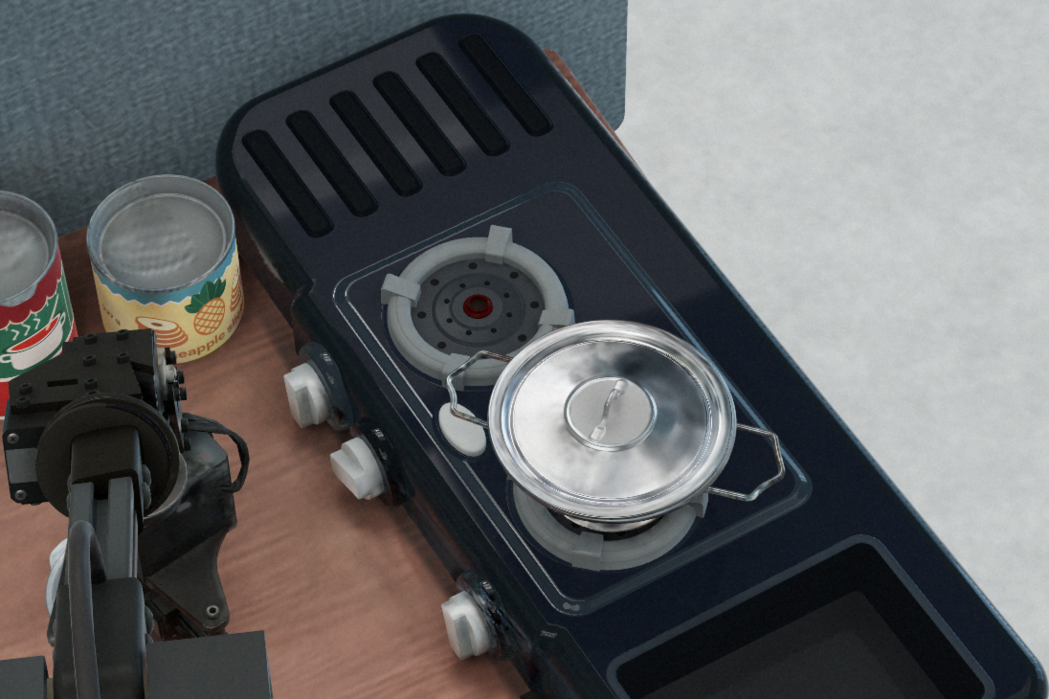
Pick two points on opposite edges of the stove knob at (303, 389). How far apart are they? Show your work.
Actual size: about 2.7 cm
Endpoints: (296, 366), (315, 424)
Size in pixels = sqrt((315 - 296)^2 + (424 - 366)^2) = 61 px
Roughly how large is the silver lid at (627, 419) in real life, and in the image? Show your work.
Actual size: about 10.0 cm
Endpoints: (487, 419), (732, 419)
Size in pixels = 732 - 487 = 245 px
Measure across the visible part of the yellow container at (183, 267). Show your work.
Actual size: about 6.5 cm
Endpoints: (94, 279), (239, 261)
Size in pixels = sqrt((239 - 94)^2 + (279 - 261)^2) = 146 px
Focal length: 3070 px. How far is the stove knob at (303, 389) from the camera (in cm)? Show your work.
Distance from the camera = focal length * actual size / size in pixels = 3070 * 2.7 / 61 = 135.9 cm
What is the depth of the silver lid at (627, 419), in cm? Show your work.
Distance from the camera = focal length * actual size / size in pixels = 3070 * 10.0 / 245 = 125.3 cm
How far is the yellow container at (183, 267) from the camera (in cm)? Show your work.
Distance from the camera = focal length * actual size / size in pixels = 3070 * 6.5 / 146 = 136.7 cm
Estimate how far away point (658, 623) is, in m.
1.263
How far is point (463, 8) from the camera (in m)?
1.489
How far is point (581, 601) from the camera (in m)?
1.267
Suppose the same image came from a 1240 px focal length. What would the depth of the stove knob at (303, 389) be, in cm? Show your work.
Distance from the camera = focal length * actual size / size in pixels = 1240 * 2.7 / 61 = 54.9 cm
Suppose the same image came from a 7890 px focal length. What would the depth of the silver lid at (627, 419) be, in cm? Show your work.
Distance from the camera = focal length * actual size / size in pixels = 7890 * 10.0 / 245 = 322.0 cm
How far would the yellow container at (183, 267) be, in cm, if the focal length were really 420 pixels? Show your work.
Distance from the camera = focal length * actual size / size in pixels = 420 * 6.5 / 146 = 18.7 cm
